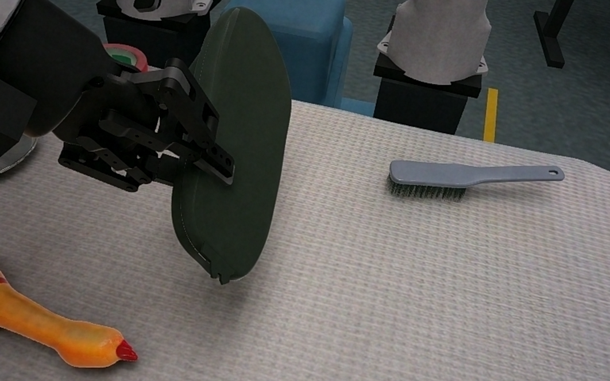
| the yellow rubber chicken seen at (98, 340) camera distance | 39.7 centimeters |
| the spot at pixel (191, 52) camera distance | 92.4 centimeters |
| the spot at pixel (151, 238) camera distance | 52.2 centimeters |
| the grey brush seen at (454, 175) camera distance | 59.4 centimeters |
